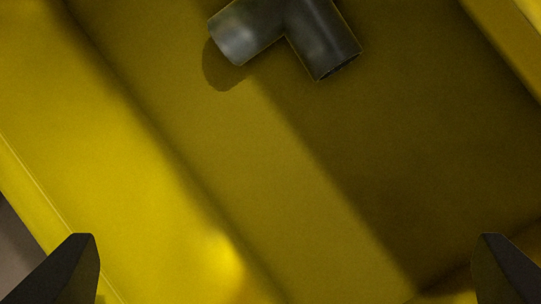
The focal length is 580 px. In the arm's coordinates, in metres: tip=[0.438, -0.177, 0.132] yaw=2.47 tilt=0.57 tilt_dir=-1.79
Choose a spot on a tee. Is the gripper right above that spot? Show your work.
Tee: at (320, 33)
Going straight down, the gripper lands at: (353, 167)
Error right in the image: about -0.010 m
Error up in the image: about 0.051 m
Image right, in the arm's axes = (cos(yaw), sin(yaw)) = (cos(2.47), sin(2.47)) = (-0.783, 0.622)
Image up, in the arm's axes = (-sin(yaw), cos(yaw)) = (-0.622, -0.783)
Move = error right * image right + error up * image up = -0.010 * (-0.783, 0.622) + 0.051 * (-0.622, -0.783) = (-0.024, -0.046) m
Goal = tip + move = (0.438, -0.177) + (-0.024, -0.046) = (0.414, -0.223) m
Distance to move = sqrt((-0.024)^2 + (-0.046)^2) = 0.052 m
Lined up (within 0.02 m)? 0.052 >= 0.02, so no
